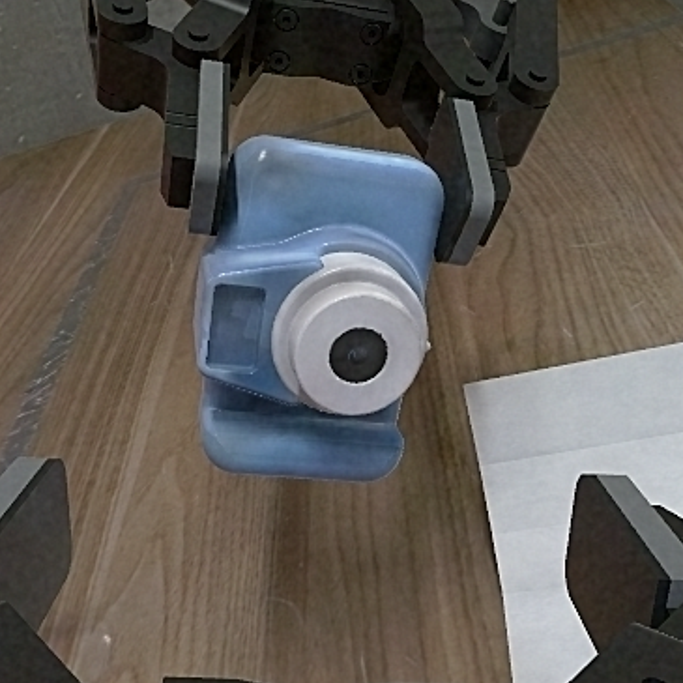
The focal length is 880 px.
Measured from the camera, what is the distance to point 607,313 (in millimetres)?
436

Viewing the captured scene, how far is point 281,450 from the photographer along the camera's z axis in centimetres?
21.2

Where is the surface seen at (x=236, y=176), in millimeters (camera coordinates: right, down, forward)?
(-24, -36, 201)

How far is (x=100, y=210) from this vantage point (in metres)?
0.779

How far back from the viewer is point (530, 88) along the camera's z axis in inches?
9.21

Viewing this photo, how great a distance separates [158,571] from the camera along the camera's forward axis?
1.203 ft

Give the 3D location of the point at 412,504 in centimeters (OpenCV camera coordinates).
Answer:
(2.9, 6.8, 36.0)

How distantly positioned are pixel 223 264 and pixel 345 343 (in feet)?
0.105

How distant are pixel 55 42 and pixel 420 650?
87.7cm

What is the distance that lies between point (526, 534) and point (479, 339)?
0.507ft

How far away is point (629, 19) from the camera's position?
2.573ft

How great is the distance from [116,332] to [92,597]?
0.240 m

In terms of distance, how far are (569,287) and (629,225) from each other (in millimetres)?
64

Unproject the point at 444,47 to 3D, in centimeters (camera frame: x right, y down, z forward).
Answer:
(2.6, -7.4, 23.7)

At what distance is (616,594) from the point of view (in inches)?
4.89

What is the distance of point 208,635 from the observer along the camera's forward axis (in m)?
0.329

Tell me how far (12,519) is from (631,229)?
0.436 metres

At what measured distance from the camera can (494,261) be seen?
0.509 meters
